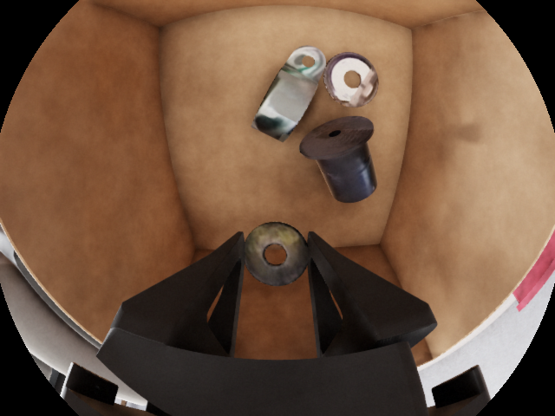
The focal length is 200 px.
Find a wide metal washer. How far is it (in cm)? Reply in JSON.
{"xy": [270, 276], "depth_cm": 10.9}
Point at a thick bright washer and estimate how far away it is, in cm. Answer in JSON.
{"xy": [351, 100], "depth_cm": 11.5}
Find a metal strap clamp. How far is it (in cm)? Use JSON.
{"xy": [296, 76], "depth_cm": 10.2}
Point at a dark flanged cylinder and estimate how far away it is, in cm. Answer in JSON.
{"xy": [323, 143], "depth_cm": 10.6}
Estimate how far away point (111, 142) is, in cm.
7.2
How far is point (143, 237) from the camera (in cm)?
10.3
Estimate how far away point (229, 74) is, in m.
0.108
